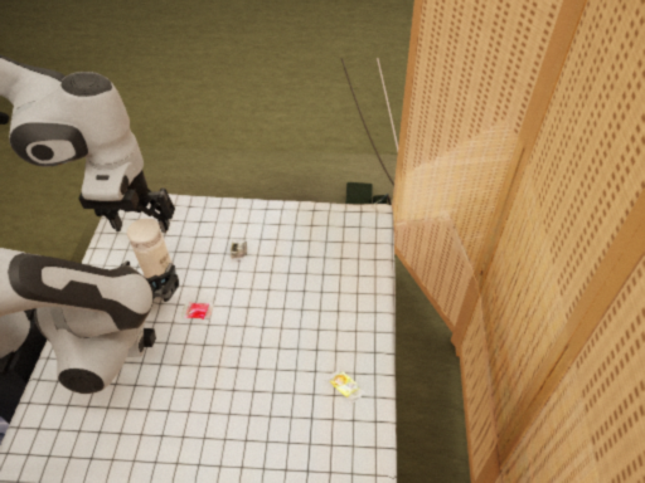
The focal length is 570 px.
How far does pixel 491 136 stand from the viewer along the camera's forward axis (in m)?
1.36

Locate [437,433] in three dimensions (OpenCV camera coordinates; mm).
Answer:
(356, 594, 1750)

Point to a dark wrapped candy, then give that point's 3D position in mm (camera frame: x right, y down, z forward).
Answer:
(241, 254), at (-185, 30, 1288)

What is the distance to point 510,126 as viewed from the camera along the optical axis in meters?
1.28

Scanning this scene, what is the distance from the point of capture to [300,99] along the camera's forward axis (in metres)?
2.90

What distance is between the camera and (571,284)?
0.94m

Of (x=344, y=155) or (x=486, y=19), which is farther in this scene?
(x=344, y=155)

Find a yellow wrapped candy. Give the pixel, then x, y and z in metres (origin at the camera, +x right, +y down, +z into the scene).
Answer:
[354,391], at (0.061, 0.284, 1.066)

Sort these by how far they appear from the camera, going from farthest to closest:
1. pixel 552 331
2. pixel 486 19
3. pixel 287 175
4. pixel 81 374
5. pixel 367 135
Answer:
pixel 367 135, pixel 287 175, pixel 486 19, pixel 552 331, pixel 81 374

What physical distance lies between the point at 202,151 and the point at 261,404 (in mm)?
1803

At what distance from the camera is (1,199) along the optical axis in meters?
2.46

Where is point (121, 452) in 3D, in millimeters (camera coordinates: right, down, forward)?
(-356, 374, 1003)

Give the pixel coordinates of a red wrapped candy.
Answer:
[199, 312]

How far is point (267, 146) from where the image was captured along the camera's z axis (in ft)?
8.73

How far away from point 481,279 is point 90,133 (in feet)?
3.69

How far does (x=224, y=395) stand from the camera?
1070 millimetres

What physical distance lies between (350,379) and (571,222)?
0.49m

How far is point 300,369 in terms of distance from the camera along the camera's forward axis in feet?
3.62

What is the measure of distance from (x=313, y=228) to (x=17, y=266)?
0.74 m

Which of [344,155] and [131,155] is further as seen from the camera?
[344,155]
